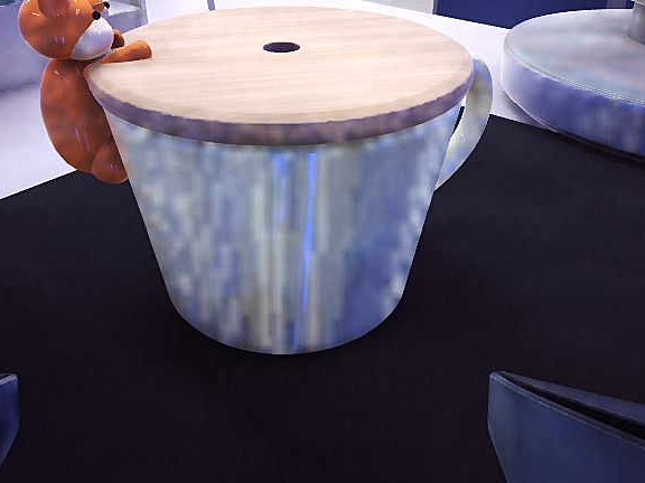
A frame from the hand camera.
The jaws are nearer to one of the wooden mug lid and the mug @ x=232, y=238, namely the mug.
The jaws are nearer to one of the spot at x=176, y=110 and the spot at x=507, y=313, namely the spot at x=176, y=110.
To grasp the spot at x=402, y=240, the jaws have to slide right.
